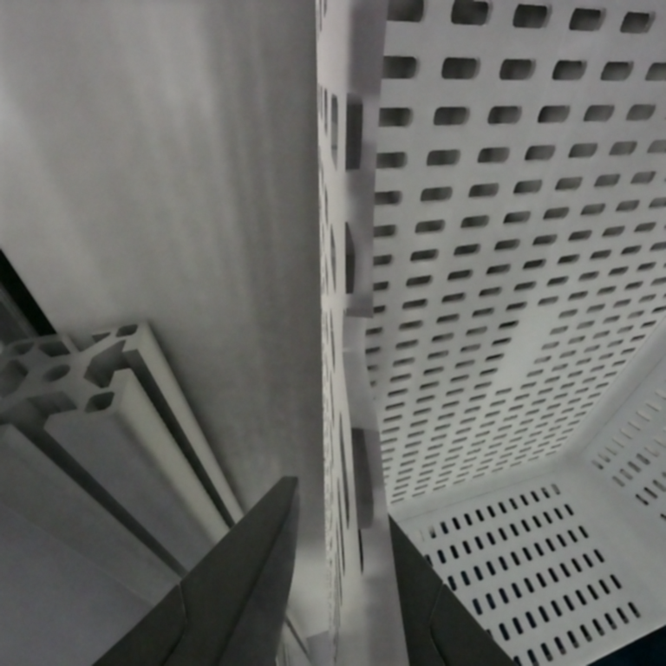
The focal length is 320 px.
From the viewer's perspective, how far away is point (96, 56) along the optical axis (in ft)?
0.227

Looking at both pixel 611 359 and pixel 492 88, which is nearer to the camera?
pixel 492 88

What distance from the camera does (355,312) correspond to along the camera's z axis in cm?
1.8

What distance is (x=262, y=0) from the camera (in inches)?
2.77

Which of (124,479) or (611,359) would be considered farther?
(611,359)

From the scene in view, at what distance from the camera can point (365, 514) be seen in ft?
0.065

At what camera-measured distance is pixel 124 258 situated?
0.095 meters

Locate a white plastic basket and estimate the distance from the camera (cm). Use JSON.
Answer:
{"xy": [362, 643], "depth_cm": 1.5}

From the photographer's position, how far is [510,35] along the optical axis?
0.247 feet

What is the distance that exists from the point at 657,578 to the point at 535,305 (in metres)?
0.223

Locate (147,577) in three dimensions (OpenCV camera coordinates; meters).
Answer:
(-0.075, 0.099, 0.132)

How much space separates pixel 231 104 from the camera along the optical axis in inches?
3.14

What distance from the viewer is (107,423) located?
0.078 meters

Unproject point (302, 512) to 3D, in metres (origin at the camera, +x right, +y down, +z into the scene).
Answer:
(-0.021, 0.124, 0.223)

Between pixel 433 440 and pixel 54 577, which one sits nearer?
pixel 433 440

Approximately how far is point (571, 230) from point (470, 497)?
7.79 inches

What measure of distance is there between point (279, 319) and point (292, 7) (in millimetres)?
84

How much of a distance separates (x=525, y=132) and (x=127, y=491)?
0.153 metres
